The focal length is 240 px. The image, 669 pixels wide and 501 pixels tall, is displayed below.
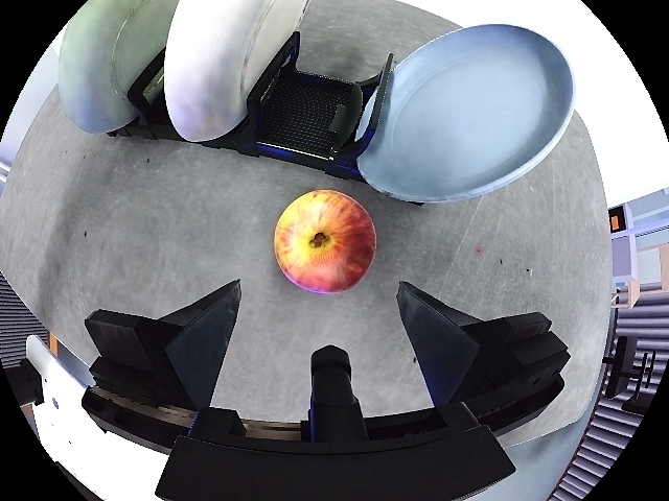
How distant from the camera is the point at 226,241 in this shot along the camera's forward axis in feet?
0.65

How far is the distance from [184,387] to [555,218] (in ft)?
1.44

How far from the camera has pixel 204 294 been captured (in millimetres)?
189

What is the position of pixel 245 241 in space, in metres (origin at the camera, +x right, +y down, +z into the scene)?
(-0.077, -0.008, 0.200)

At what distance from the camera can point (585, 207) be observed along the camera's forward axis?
27.7 centimetres

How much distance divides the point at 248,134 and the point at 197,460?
213 mm

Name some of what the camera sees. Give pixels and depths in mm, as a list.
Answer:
- blue plate [471, 130]: 139 mm
- black plate rack [318, 103]: 219 mm

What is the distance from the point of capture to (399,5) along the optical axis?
30.0cm

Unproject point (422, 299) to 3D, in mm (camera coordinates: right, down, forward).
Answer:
(42, 23, 109)

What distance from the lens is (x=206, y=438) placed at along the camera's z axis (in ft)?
0.09

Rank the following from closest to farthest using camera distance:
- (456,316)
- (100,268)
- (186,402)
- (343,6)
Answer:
(186,402)
(456,316)
(100,268)
(343,6)

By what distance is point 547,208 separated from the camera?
25.4 cm

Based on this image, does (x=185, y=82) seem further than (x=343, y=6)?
No

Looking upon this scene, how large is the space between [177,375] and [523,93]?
245 millimetres

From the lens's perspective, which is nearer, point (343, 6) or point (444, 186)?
point (444, 186)

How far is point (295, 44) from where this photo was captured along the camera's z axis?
170 mm

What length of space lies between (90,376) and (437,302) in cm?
166.2

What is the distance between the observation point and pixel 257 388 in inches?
7.15
